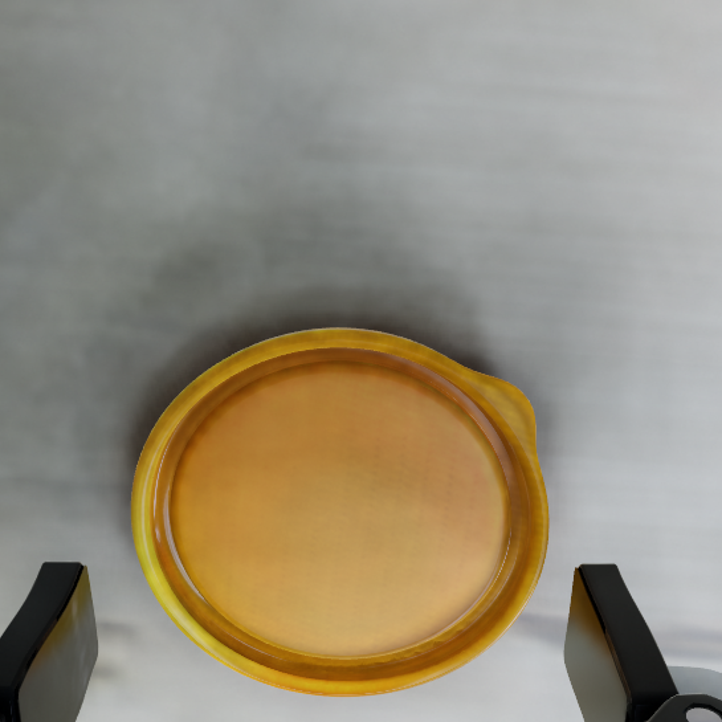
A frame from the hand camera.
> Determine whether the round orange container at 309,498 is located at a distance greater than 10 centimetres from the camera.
yes
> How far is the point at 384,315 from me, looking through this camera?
16.9 centimetres
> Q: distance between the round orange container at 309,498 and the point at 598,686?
6.2 centimetres
